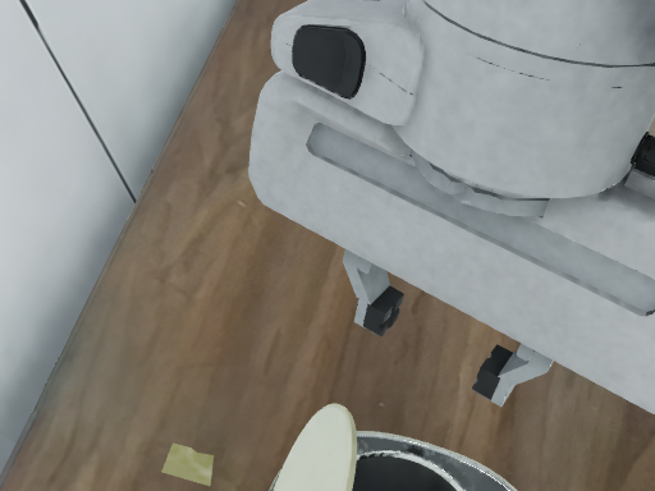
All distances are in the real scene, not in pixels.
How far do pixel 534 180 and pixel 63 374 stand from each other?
1.584 ft

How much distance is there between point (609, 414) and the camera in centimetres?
54.6

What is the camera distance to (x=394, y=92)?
240 mm

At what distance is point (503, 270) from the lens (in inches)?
10.81

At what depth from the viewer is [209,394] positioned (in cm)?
58.3

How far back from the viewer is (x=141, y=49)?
75.5 cm

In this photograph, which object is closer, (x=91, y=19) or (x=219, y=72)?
(x=91, y=19)

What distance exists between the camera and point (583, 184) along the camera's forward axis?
0.23 m

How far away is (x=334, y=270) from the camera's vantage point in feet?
2.06

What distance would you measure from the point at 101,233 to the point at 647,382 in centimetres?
62.7

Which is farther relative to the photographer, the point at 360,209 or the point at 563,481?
the point at 563,481

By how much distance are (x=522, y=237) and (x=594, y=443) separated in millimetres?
331

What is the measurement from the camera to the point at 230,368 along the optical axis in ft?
1.94

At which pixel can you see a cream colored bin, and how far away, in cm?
[329, 468], 31.3 cm

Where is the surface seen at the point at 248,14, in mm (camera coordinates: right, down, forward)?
(-85, -249, 801)

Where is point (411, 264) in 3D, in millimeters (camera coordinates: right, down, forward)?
(34, 7, 298)

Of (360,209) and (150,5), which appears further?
(150,5)

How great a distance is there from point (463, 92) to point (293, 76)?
0.07 m
